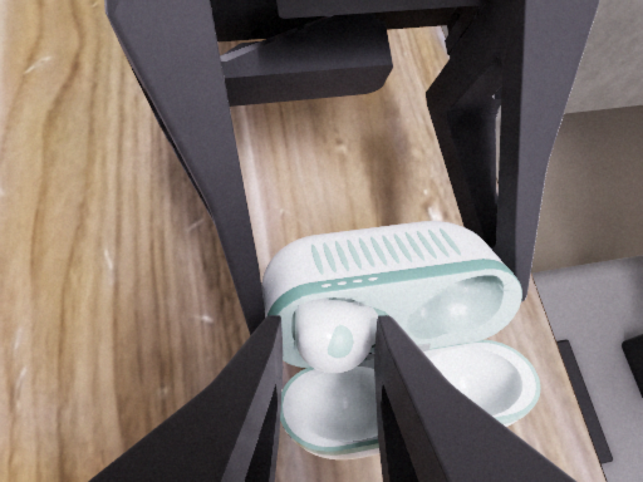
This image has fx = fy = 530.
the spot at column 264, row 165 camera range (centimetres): 23.4
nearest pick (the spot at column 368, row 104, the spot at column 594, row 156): spot at column 368, row 104
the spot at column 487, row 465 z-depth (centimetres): 6.1
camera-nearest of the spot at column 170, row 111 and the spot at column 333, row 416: spot at column 170, row 111
